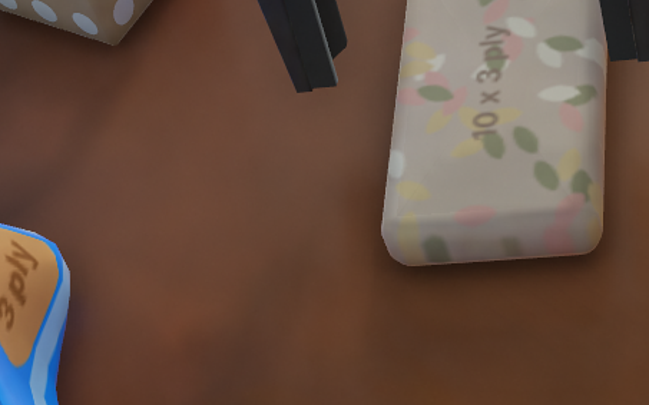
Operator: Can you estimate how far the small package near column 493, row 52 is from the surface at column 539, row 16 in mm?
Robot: around 18 mm
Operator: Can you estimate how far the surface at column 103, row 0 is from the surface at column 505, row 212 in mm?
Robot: around 170 mm
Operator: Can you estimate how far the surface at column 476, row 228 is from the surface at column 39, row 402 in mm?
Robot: around 132 mm
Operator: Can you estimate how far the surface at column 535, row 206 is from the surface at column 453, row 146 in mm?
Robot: around 34 mm
